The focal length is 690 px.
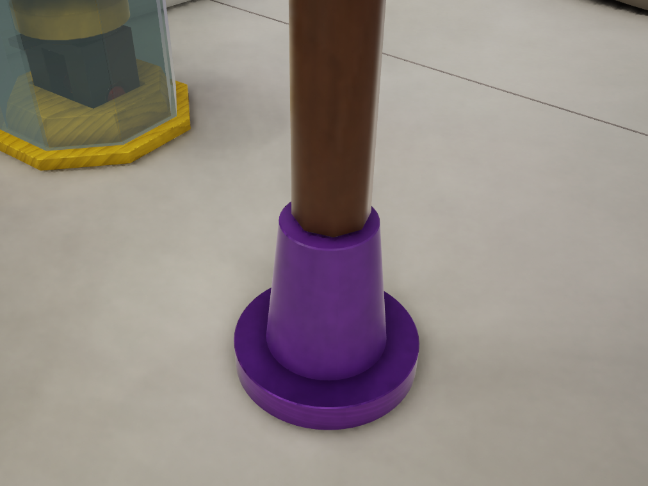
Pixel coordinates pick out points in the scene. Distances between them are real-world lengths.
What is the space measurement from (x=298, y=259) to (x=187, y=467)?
0.053m

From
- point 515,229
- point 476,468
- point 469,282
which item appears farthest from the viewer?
point 515,229

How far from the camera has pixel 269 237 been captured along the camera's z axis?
218mm

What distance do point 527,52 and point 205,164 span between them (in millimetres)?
179

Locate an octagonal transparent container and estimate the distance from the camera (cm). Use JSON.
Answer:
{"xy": [70, 36], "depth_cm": 22.4}

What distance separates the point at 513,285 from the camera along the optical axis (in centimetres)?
20.1

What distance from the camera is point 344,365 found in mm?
158

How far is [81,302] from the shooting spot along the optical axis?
192 mm

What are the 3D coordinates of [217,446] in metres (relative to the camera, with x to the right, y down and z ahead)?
(-0.024, 0.046, 0.155)

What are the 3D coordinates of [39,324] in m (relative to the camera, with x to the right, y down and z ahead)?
(-0.078, 0.022, 0.185)

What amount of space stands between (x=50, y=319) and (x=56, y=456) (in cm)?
4.6

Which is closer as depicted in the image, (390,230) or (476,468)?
(476,468)

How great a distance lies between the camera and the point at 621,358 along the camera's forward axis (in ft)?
0.589

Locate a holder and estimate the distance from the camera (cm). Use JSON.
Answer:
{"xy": [346, 343], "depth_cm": 15.5}

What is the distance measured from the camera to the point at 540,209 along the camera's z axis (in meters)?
0.232

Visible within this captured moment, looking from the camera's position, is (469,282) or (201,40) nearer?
(469,282)

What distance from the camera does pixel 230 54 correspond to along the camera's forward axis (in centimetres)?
33.4

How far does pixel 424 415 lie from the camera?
0.164m

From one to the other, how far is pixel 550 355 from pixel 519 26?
24.0 cm
